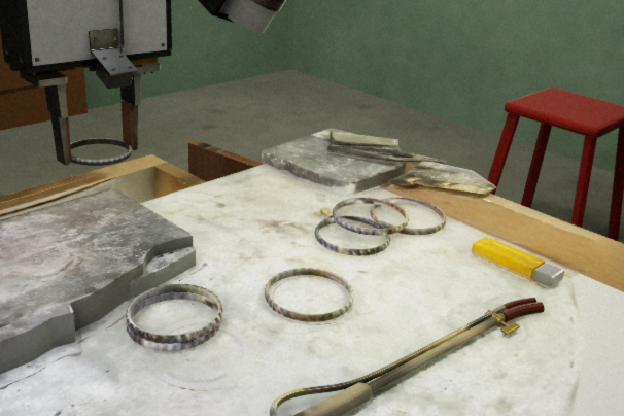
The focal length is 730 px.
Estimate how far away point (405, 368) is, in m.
0.447
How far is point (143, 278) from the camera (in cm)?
51.0
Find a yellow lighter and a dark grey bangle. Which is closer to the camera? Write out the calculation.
Yellow lighter: pixel (522, 267), depth ≈ 57.2 cm
Dark grey bangle: pixel (128, 146), depth ≈ 72.0 cm
Comparison: 57.2 < 72.0
Closer to the camera: yellow lighter
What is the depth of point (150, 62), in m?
0.697
